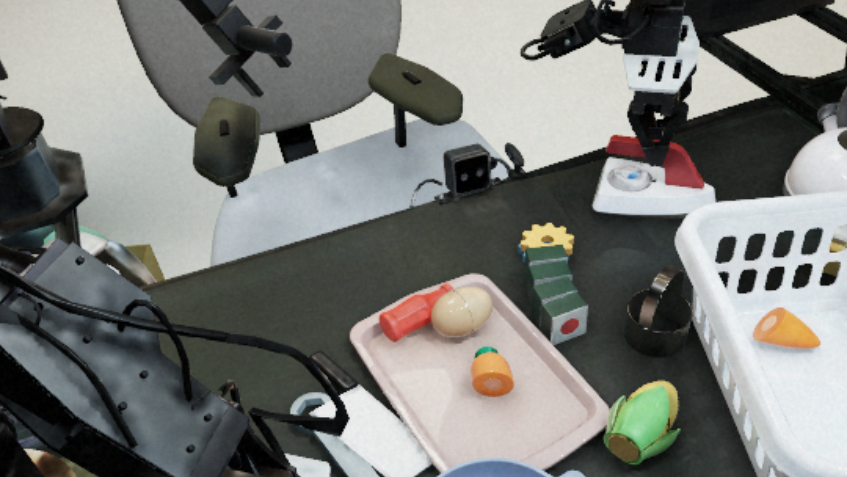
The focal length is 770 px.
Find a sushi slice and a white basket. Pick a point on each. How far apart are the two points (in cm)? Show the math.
Sushi slice: pixel (559, 322), depth ≈ 68.1 cm
White basket: pixel (810, 426), depth ≈ 61.7 cm
Offset in the image plane ≈ 20.7 cm
Depth offset = 68.1 − 61.7 = 6.4 cm
Total distance = √(offset in the image plane² + depth offset²) = √(20.7² + 6.4²) = 21.7 cm
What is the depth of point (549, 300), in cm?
69.4
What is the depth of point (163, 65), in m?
1.25
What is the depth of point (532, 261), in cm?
72.5
